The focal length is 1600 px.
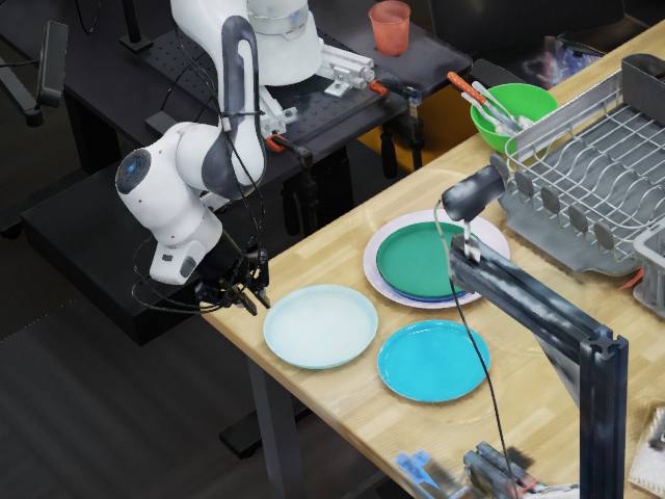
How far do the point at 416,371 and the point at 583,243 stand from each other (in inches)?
15.09

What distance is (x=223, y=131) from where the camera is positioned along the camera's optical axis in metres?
2.29

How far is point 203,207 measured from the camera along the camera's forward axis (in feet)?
7.84

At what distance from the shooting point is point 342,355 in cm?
254.9

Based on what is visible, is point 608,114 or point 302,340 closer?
point 302,340

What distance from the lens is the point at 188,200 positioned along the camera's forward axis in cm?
235.7

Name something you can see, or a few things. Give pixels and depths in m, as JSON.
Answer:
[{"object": "red container", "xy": [383, 24], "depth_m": 3.007}, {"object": "light turquoise plate", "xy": [308, 321], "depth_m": 2.612}, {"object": "bright blue plate", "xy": [449, 367], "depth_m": 2.507}, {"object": "silver serving spoon", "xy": [501, 129], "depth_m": 2.901}, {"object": "knife", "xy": [460, 82], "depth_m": 2.898}]

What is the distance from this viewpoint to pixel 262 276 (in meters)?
2.49

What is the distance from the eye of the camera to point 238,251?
245.6 cm

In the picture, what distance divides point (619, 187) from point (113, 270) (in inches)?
54.34

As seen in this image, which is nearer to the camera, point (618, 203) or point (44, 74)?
point (44, 74)

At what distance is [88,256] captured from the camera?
3.74 meters

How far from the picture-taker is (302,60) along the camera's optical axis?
114.33 inches

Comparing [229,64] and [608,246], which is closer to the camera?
[229,64]

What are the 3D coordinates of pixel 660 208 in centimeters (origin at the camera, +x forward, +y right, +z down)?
(270.0, 55.3, -6.9)

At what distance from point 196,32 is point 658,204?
0.83 meters

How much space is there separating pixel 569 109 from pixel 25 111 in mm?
992

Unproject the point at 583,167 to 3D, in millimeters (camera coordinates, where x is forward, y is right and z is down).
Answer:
(2798, 439, -143)
